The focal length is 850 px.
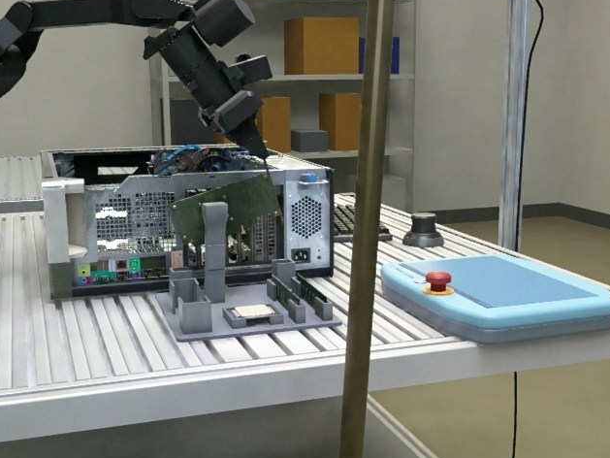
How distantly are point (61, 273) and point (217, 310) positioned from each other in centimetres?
23.6

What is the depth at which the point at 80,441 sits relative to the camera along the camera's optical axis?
192.3cm

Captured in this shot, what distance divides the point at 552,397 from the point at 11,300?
183.1 cm

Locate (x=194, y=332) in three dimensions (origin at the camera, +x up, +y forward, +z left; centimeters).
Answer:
(-12.5, 101.9, 13.3)

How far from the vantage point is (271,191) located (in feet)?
3.92

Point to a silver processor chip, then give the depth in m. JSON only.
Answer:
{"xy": [252, 312], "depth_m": 1.057}

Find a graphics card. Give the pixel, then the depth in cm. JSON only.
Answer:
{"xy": [243, 204], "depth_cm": 118.8}

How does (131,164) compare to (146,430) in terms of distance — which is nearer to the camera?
(131,164)

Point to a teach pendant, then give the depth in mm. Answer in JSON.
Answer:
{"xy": [497, 310], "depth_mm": 994}

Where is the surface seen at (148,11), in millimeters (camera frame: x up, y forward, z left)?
(282, 1102, 203)

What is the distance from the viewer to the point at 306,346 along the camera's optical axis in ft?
3.23

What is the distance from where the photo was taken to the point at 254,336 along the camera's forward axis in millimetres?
1026

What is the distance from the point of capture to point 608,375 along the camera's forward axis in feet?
8.97

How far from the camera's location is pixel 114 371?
2.987 feet

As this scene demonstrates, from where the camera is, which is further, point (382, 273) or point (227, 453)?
point (227, 453)

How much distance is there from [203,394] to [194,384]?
1.5 centimetres

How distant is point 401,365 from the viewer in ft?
3.15

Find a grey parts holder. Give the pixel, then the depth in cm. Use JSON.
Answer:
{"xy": [200, 316], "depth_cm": 101.8}

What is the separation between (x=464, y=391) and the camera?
2.60 m

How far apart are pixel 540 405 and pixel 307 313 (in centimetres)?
161.1

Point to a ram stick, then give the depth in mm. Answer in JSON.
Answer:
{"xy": [309, 299], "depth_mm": 1132}

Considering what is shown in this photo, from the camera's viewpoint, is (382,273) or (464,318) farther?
(382,273)
